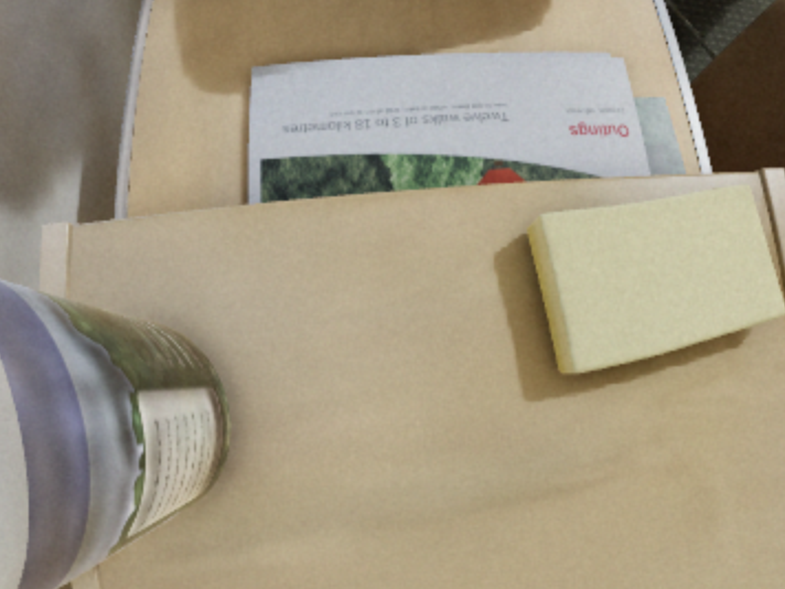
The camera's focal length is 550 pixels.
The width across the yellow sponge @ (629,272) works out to 6.5 cm.
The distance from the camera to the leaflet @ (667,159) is 30.7 cm.
